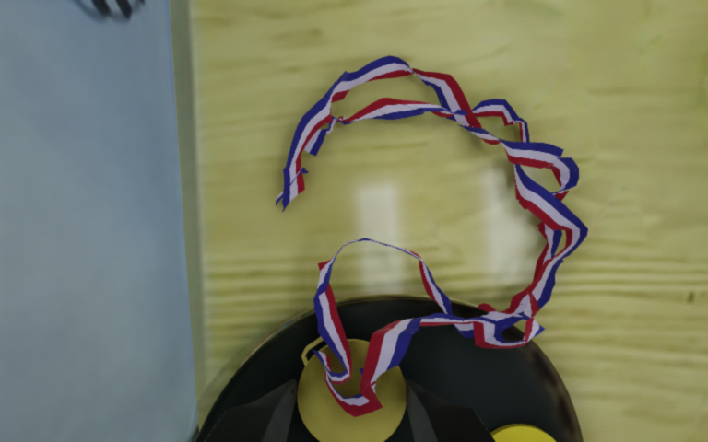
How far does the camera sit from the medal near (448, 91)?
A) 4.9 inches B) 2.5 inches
A
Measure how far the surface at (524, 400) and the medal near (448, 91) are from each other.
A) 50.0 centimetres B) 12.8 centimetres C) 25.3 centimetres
B
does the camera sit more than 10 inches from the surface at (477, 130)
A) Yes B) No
B
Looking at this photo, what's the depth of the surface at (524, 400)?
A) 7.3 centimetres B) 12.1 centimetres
B
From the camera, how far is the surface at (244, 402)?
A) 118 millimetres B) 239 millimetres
A
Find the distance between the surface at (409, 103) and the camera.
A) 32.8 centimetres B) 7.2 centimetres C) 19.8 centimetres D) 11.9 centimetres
D
